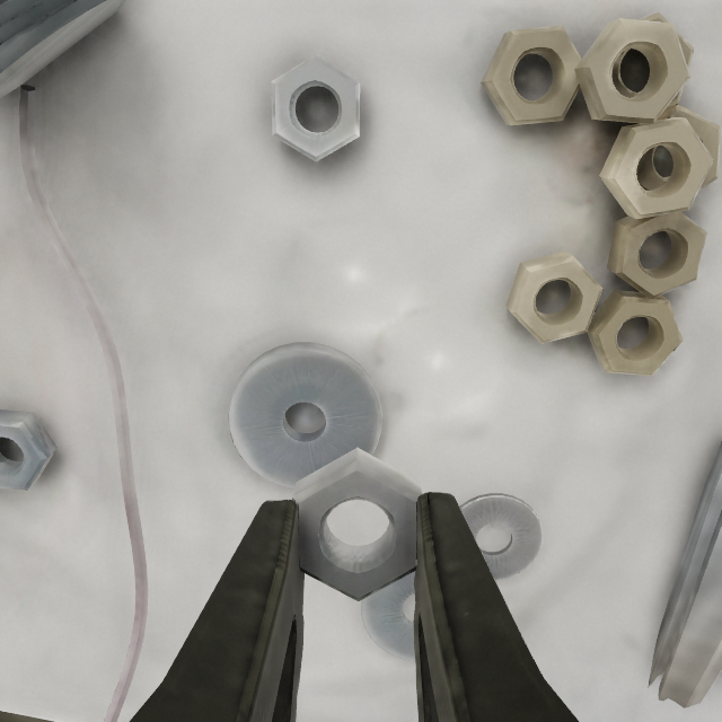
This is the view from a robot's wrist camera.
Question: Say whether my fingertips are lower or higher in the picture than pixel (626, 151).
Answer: lower

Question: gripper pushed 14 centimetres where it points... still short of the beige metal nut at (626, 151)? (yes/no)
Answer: no

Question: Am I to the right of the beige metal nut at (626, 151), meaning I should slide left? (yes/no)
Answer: no

